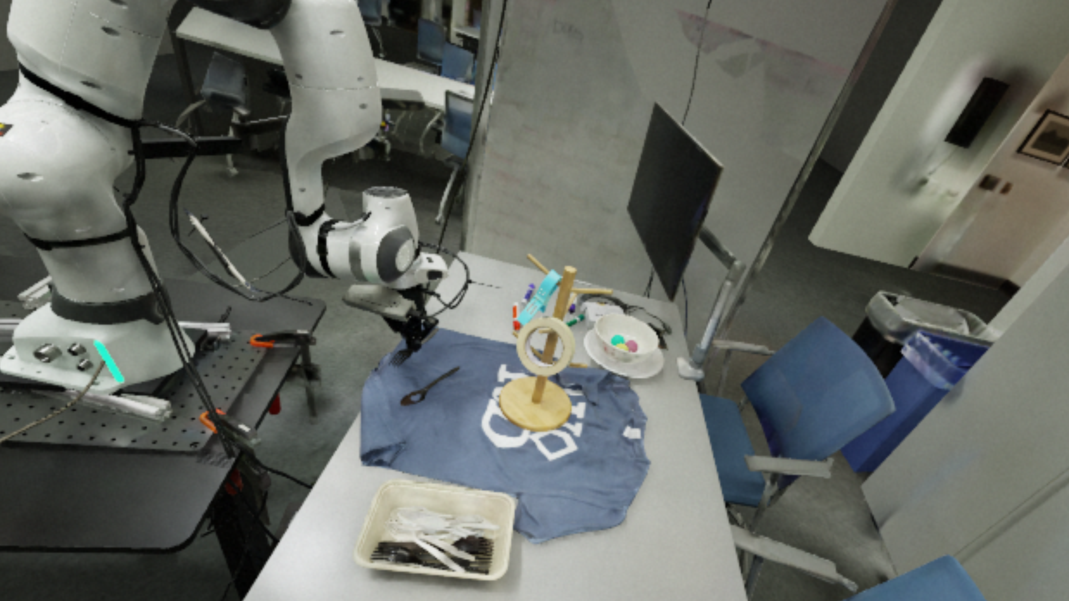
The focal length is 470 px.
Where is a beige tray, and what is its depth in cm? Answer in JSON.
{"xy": [496, 505], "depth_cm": 79.9}
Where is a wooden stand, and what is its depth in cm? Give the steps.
Position in the image: (524, 404)
Opposite edges: (499, 403), (571, 403)
Apparent size = 571 − 499 = 72 px
Real size ≈ 16.3 cm
Depth = focal length × real size ÷ apparent size = 470 × 16.3 ÷ 72 = 106.4 cm
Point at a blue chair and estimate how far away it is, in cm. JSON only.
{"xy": [824, 380], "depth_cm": 144.1}
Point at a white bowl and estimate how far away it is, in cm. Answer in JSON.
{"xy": [638, 330], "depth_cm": 132.7}
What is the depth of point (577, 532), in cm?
82.6
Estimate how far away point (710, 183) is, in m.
1.090
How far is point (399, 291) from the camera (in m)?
0.908
